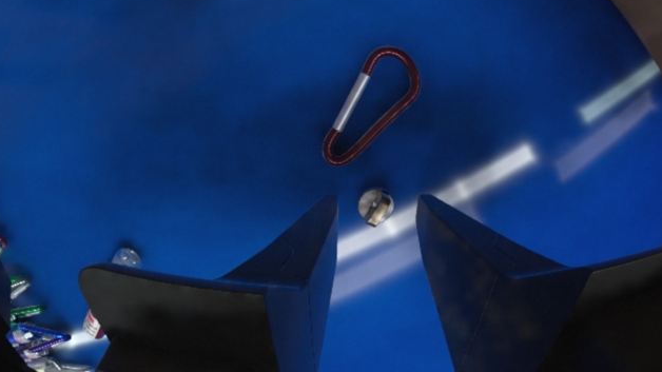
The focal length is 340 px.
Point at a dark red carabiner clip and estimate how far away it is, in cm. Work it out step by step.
Position in the image: (344, 159)
Edge pixels: (346, 164), (405, 52)
Span in the image = √((405 − 346)² + (164 − 52)²) = 127 px
Physical span ≈ 4.3 cm
Distance = focal length × physical span ÷ span in the image = 340 × 4.3 ÷ 127 = 11.5 cm
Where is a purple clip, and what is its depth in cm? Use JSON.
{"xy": [37, 347], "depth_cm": 11.0}
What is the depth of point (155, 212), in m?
0.119
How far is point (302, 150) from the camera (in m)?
0.117
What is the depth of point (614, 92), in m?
0.117
